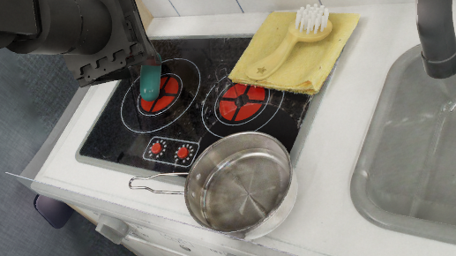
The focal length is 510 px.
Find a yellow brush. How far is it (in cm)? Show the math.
Position in the image: (304, 25)
Edges: (255, 80), (327, 8)
Apparent size = √((327 - 255)² + (80 - 8)²) = 102 px
Actual size ≈ 9.6 cm
Distance from the camera = focal length × actual size / apparent size = 510 × 9.6 / 102 = 48.0 cm
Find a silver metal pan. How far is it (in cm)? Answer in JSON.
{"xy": [256, 168], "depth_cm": 46.0}
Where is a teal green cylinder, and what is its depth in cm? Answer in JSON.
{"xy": [147, 93], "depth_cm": 57.7}
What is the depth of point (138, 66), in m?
0.645
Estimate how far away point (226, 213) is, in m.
0.450
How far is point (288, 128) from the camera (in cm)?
46.8
